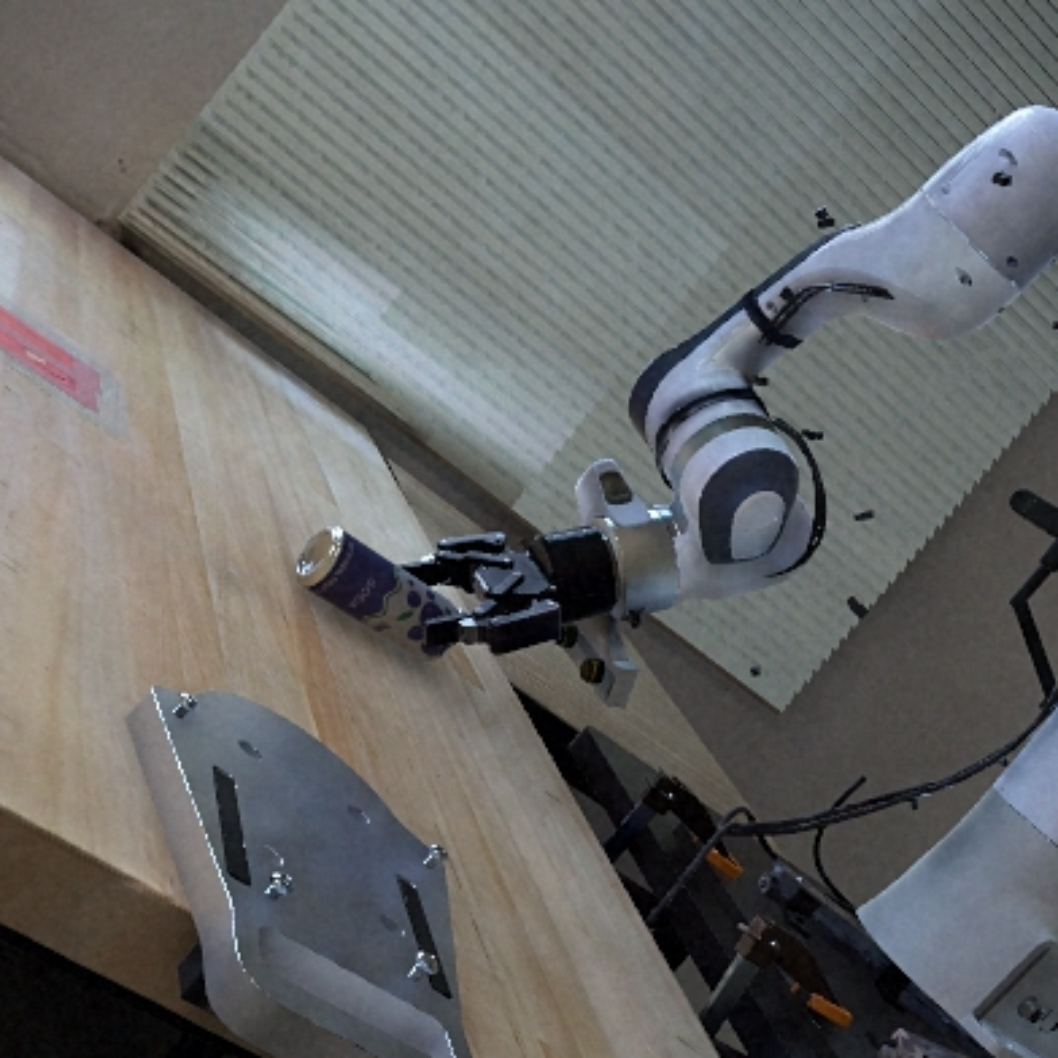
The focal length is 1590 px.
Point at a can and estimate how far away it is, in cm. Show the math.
Pixel: (354, 592)
Edges: (361, 623), (398, 567)
Apparent size = sqrt((398 - 361)^2 + (623 - 567)^2) = 67 px
Real size ≈ 5.1 cm
Depth = focal length * real size / apparent size = 1590 * 5.1 / 67 = 121.0 cm
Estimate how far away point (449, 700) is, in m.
1.238
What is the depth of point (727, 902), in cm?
117.7
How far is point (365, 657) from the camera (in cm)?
117.3
